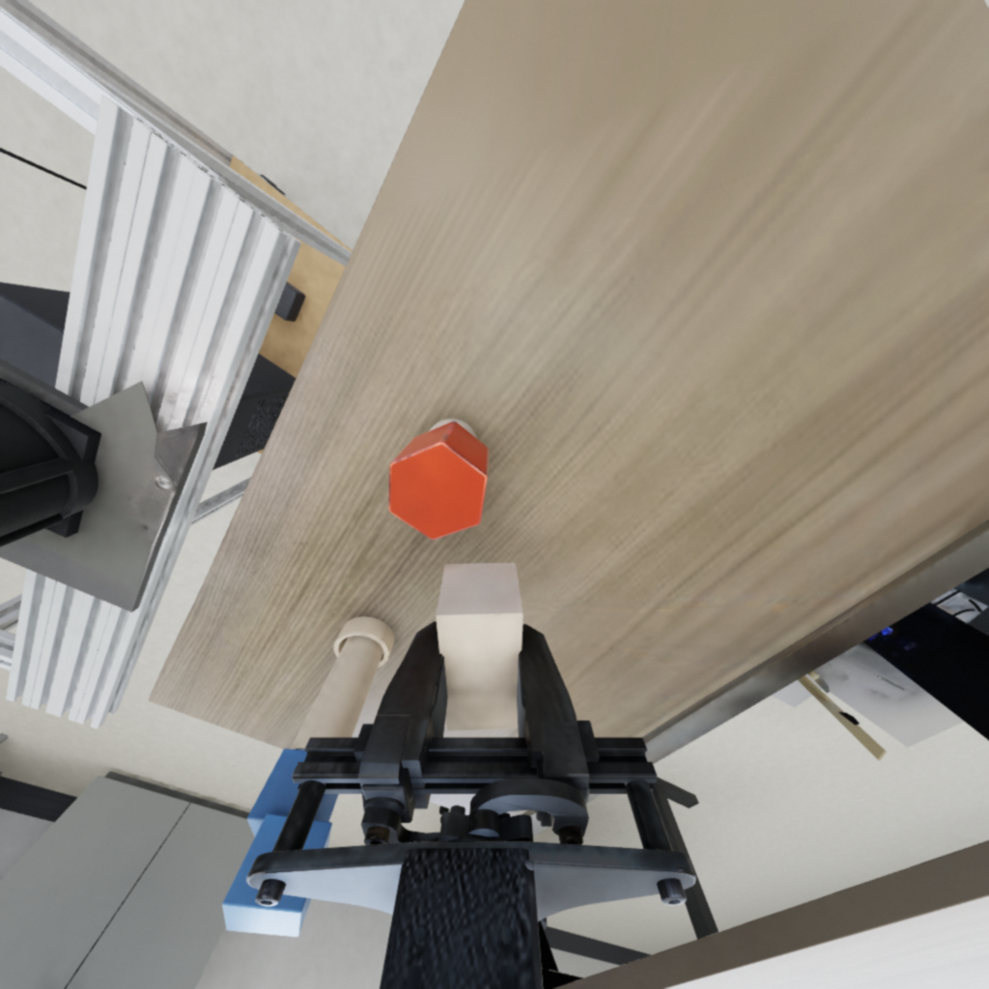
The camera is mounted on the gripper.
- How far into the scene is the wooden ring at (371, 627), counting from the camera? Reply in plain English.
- Estimated at 24.4 cm.
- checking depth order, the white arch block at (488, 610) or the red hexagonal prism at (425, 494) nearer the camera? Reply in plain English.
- The white arch block is nearer the lens.
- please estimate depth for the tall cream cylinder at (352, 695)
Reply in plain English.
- It's roughly 20.3 cm from the lens.
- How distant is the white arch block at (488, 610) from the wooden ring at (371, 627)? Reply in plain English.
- About 17.7 cm apart.
